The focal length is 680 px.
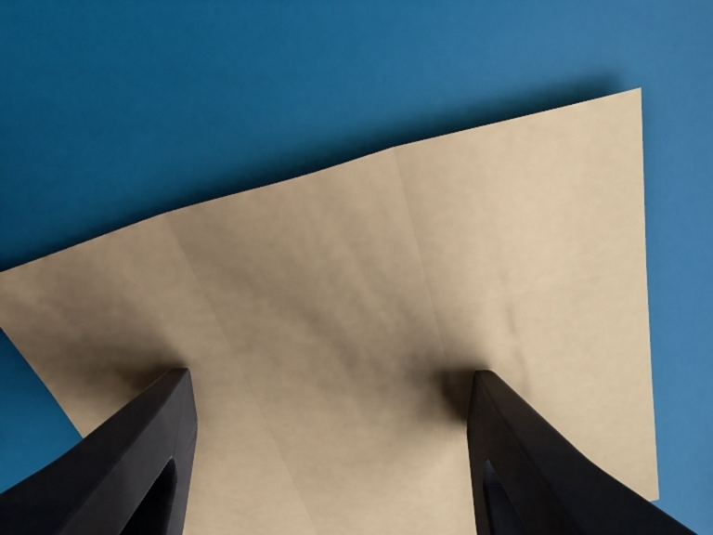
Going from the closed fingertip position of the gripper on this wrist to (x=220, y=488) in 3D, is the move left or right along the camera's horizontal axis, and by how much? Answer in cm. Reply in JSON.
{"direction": "left", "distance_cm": 2.2}

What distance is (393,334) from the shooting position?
0.108m

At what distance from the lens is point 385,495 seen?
12.9 cm

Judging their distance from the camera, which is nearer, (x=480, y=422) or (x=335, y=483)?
(x=480, y=422)

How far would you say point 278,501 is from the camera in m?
0.132

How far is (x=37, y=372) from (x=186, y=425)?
1.06 inches

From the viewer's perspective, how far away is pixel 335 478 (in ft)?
0.418

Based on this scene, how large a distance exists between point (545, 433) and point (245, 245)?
0.157ft

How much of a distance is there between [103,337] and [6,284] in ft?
0.053

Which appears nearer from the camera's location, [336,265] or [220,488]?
[336,265]

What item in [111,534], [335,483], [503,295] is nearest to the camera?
[111,534]

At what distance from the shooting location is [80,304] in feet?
0.345

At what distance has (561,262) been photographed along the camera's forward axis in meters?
0.102

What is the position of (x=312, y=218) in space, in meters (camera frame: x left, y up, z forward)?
(0.006, 0.007, 0.094)

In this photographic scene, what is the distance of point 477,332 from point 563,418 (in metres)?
0.026

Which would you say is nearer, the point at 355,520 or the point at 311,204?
the point at 311,204

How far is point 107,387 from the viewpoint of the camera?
11.6 cm

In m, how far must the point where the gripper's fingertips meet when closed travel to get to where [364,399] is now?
0.006

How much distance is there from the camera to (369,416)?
0.385ft

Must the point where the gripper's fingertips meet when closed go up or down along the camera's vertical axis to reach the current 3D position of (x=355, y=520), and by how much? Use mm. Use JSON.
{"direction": "down", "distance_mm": 27}

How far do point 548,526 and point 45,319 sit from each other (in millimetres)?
79

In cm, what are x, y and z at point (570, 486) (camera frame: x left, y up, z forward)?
(-2.4, -2.4, 7.5)

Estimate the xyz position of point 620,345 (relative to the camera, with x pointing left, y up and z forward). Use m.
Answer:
(-0.043, -0.013, 0.112)

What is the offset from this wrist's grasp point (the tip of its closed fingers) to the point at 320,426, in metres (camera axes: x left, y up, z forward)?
(0.002, -0.006, 0.003)

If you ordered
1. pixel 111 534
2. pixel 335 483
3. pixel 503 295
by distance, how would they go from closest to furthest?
pixel 111 534 → pixel 503 295 → pixel 335 483

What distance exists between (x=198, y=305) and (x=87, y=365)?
0.023 m

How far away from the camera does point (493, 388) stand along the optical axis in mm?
104
